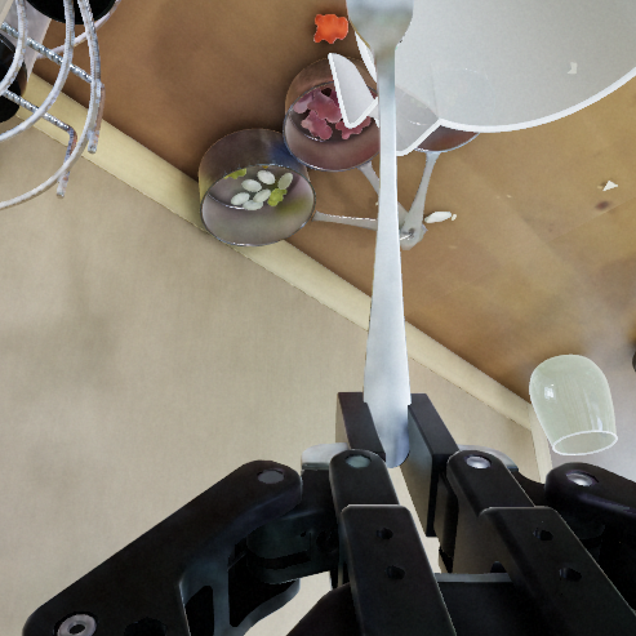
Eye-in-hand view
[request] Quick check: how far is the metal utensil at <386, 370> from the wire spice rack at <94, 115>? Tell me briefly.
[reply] Straight line: 14.5 centimeters.
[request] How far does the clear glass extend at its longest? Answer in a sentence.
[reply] I make the clear glass about 11.3 centimeters.
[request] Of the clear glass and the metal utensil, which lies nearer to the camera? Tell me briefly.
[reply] Closer: the metal utensil
